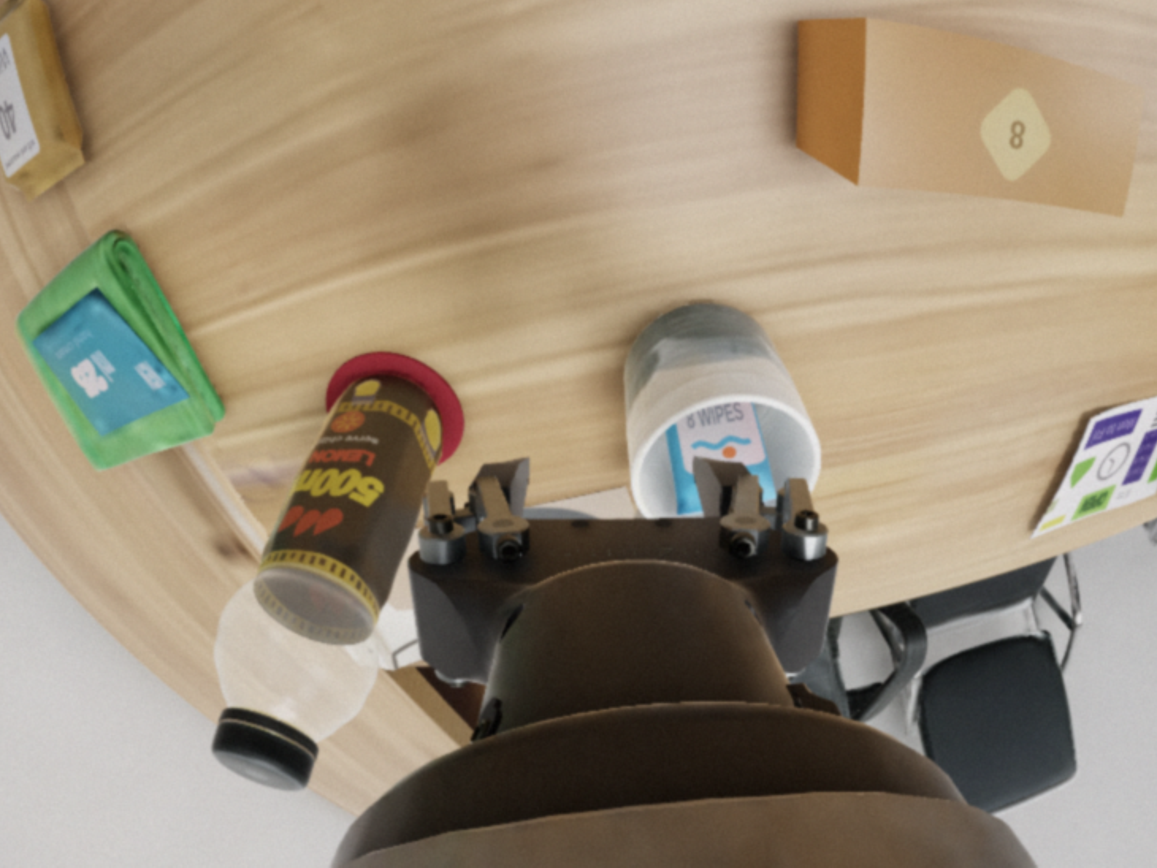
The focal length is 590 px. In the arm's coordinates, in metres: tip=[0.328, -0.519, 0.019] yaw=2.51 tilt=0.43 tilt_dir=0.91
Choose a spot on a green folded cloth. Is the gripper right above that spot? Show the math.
Green folded cloth: pixel (151, 312)
Spot straight below the gripper: (607, 333)
Gap right in the image ≈ -0.281 m
Gap up in the image ≈ 0.036 m
Image right, in the arm's axes = (cos(yaw), sin(yaw)) = (cos(2.51), sin(2.51)) = (-0.807, 0.590)
Image up, in the arm's axes = (-sin(yaw), cos(yaw)) = (-0.590, -0.807)
Move = gap right × image right + gap up × image up = -0.281 × (-0.807, 0.590) + 0.036 × (-0.590, -0.807) = (0.206, -0.195) m
Goal = tip + move = (0.328, -0.519) + (0.206, -0.195) = (0.534, -0.714) m
Distance to move = √(0.206² + (-0.195)²) = 0.284 m
Lined up (within 0.02 m)? 0.284 ≥ 0.02, so no
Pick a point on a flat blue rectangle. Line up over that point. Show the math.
Flat blue rectangle: pixel (89, 347)
Spot straight below the gripper: (607, 333)
Gap right in the image ≈ -0.338 m
Gap up in the image ≈ 0.023 m (measured parallel to the ground, though from here the point appears below the landing spot)
Image right, in the arm's axes = (cos(yaw), sin(yaw)) = (cos(2.51), sin(2.51)) = (-0.807, 0.590)
Image up, in the arm's axes = (-sin(yaw), cos(yaw)) = (-0.590, -0.807)
Move = gap right × image right + gap up × image up = -0.338 × (-0.807, 0.590) + 0.023 × (-0.590, -0.807) = (0.259, -0.218) m
Goal = tip + move = (0.328, -0.519) + (0.259, -0.218) = (0.587, -0.737) m
Distance to move = √(0.259² + (-0.218)²) = 0.339 m
Lined up to begin with (within 0.02 m)? 0.339 ≥ 0.02, so no
